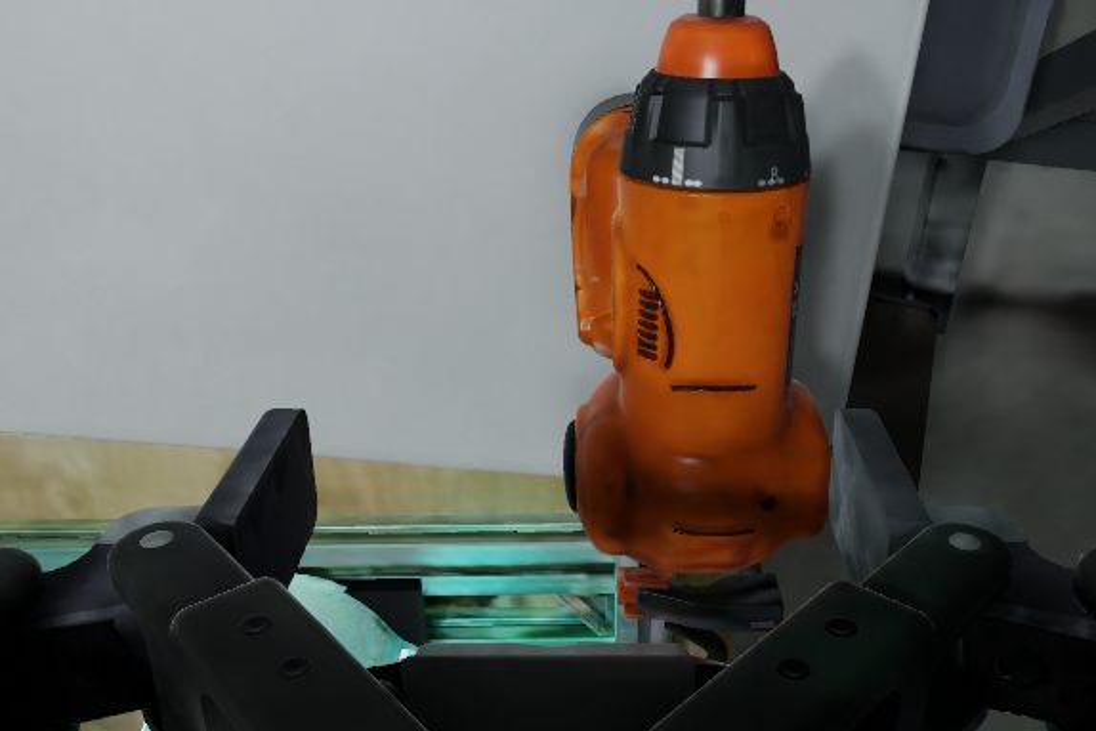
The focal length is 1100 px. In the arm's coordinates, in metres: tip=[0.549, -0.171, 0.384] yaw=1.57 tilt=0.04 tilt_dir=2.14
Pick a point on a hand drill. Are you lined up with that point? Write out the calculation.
Hand drill: at (695, 495)
Where the gripper would land: (571, 104)
Gap right in the image ≈ 0.033 m
Gap up in the image ≈ -0.062 m
Image right, in the arm's axes = (cos(yaw), sin(yaw)) = (cos(1.57), sin(1.57)) = (0.001, 1.000)
Image up, in the arm's axes = (-sin(yaw), cos(yaw)) = (-1.000, 0.001)
Move = gap right · image right + gap up · image up = 0.033 · (0.001, 1.000) + (-0.062) · (-1.000, 0.001) = (0.062, 0.033) m
New position = tip + move = (0.549, -0.171) + (0.062, 0.033) = (0.611, -0.138) m
Length of the move = √(0.062² + 0.033²) = 0.070 m
Lined up (within 0.02 m)? 0.070 ≥ 0.02, so no
